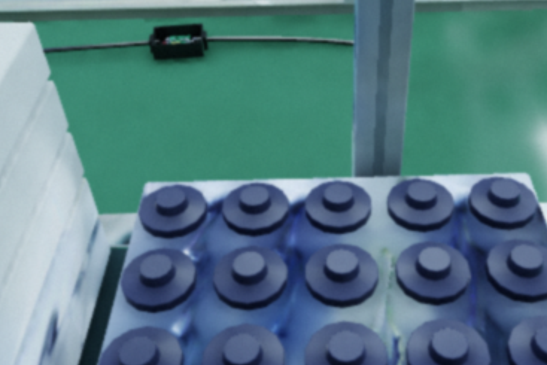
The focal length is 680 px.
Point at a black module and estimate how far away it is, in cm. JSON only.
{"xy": [181, 46], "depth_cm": 84.1}
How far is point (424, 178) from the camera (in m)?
0.529
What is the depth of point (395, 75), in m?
0.484
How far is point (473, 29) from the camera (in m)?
0.899
